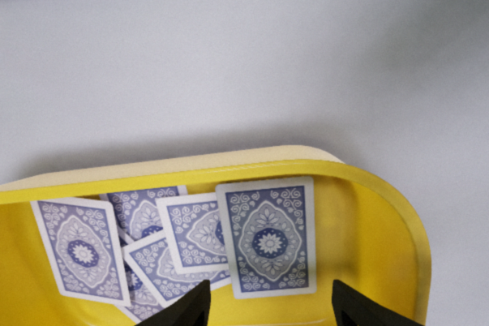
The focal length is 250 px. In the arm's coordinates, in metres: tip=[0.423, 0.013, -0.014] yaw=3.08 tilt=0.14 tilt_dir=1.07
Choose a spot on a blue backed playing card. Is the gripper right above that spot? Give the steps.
Blue backed playing card: pixel (279, 238)
Where the gripper would land: (272, 251)
Error right in the picture: about 0.004 m
Error up in the picture: about 0.009 m
Picture right, in the arm's axes = (cos(yaw), sin(yaw)) = (cos(3.08), sin(3.08)) = (-0.998, 0.062)
Picture up, in the arm's axes = (-sin(yaw), cos(yaw)) = (-0.062, -0.998)
Move = error right * picture right + error up * picture up = 0.004 * (-0.998, 0.062) + 0.009 * (-0.062, -0.998) = (-0.005, -0.009) m
New position = tip + move = (0.423, 0.013) + (-0.005, -0.009) = (0.418, 0.004) m
Distance to move = sqrt((-0.005)^2 + (-0.009)^2) = 0.010 m
Lined up (within 0.02 m)? 0.010 < 0.02, so yes
